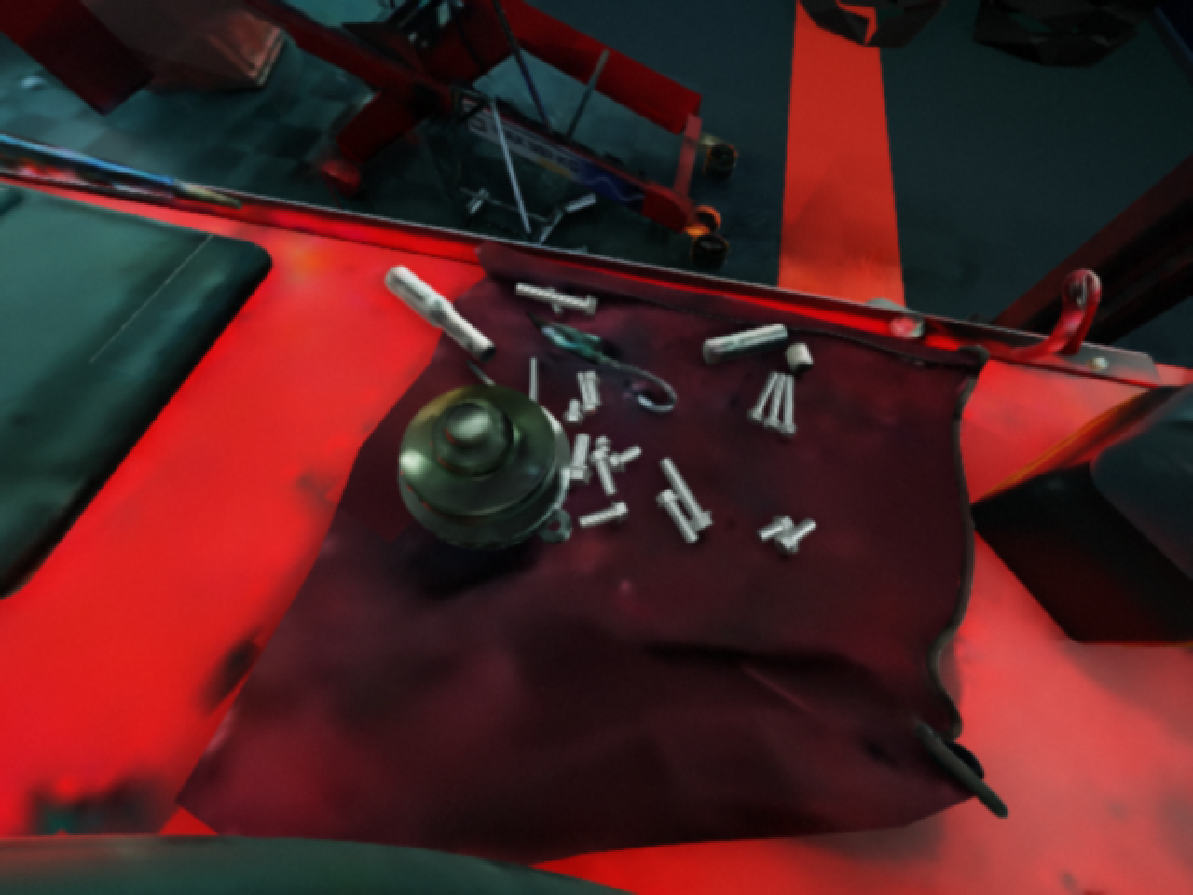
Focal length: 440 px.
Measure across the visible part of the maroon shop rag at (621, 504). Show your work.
Real span ~ 27.0 cm
Opposite edges: (586, 853), (644, 281)
Span in pixels = sqrt((644 - 586)**2 + (853 - 281)**2) = 575 px
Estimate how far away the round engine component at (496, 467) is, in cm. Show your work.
Real span ~ 6.5 cm
Opposite edges: (398, 467), (572, 467)
Span in pixels = 572 - 398 = 174 px
Depth = focal length * real span / span in pixels = 440 * 6.5 / 174 = 16.4 cm
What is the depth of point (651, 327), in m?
0.268
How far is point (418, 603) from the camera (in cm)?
19.2
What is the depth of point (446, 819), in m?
0.151
